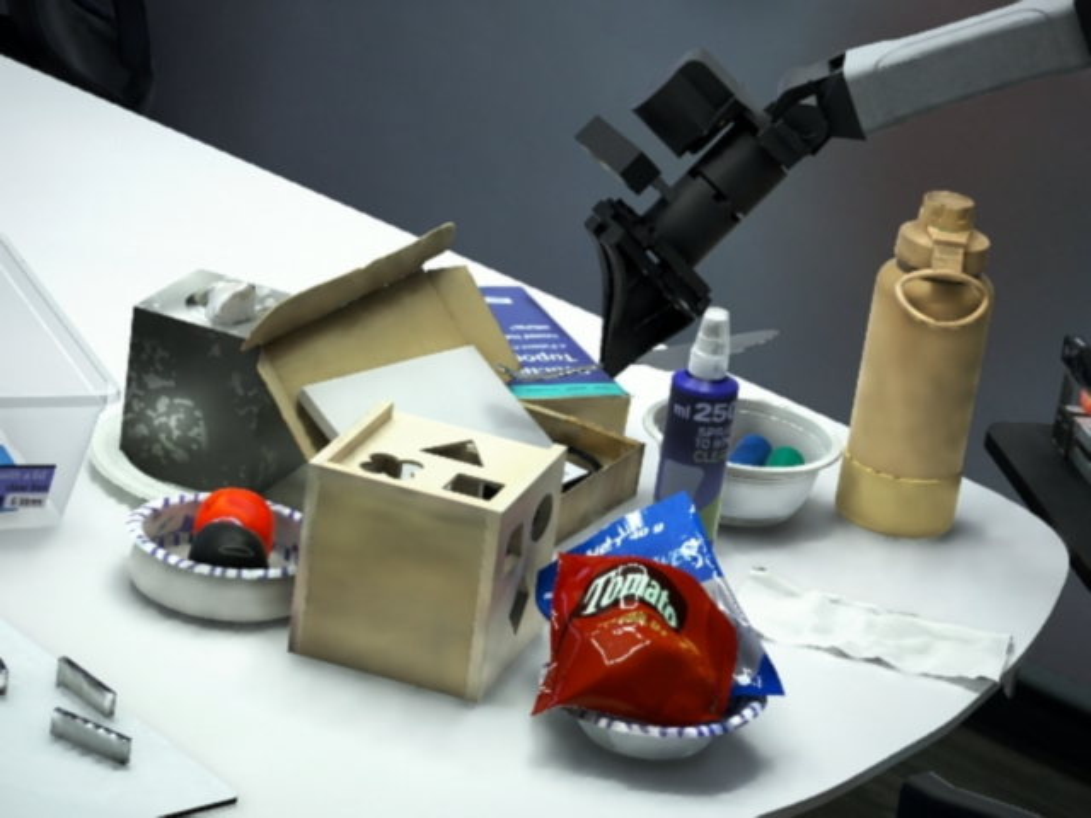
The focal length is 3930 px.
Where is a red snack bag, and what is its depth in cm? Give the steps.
Pixel: (609, 621)
Opposite edges: (550, 632), (736, 649)
Apparent size = √((736 − 550)² + (649 − 632)²) = 187 px
Physical size ≈ 12.5 cm
Depth = focal length × physical size ÷ apparent size = 3930 × 12.5 ÷ 187 = 262.7 cm
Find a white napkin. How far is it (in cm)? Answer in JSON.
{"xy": [878, 638], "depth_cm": 285.1}
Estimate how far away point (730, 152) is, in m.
2.976
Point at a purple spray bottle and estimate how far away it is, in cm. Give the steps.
Pixel: (694, 414)
Opposite edges: (661, 442), (729, 453)
Apparent size = √((729 − 661)² + (453 − 442)²) = 69 px
Physical size ≈ 5.1 cm
Depth = focal length × physical size ÷ apparent size = 3930 × 5.1 ÷ 69 = 290.5 cm
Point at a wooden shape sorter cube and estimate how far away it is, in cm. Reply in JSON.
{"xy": [449, 616], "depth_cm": 264.9}
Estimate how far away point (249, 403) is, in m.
2.889
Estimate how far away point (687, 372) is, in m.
2.903
